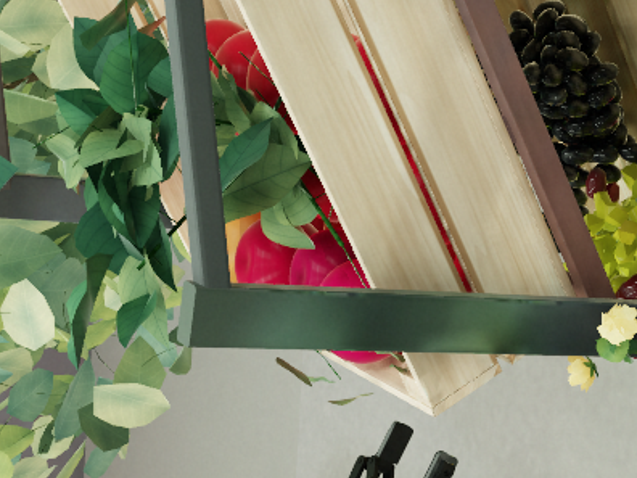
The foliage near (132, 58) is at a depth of 4.2 feet.
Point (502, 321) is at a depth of 3.9 feet.
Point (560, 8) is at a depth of 5.2 feet.
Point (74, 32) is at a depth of 4.5 feet.
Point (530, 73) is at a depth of 5.0 feet.
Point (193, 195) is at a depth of 3.5 feet.
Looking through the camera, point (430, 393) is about 4.0 feet away.
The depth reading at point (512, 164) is 4.0 feet.
